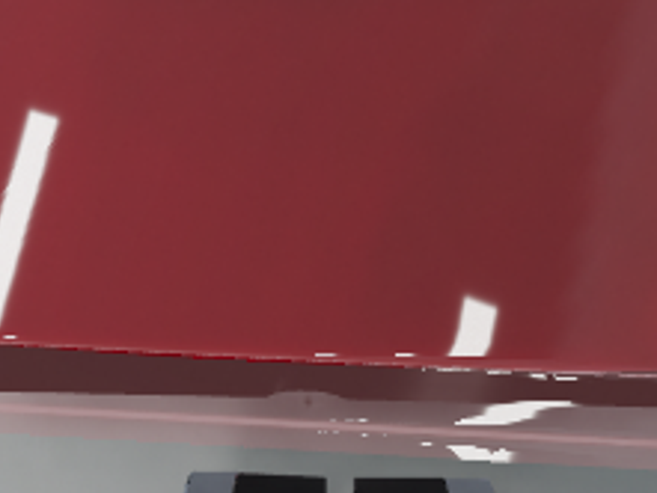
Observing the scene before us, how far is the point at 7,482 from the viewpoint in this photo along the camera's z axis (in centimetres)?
17.0

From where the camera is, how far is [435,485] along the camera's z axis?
0.086 m

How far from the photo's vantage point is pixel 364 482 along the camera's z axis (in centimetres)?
8.6

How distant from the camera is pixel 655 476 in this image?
0.565 feet

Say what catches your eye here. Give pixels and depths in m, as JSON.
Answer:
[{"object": "red rectangular slab", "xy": [206, 135], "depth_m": 0.113}]

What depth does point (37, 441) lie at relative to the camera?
0.171 metres
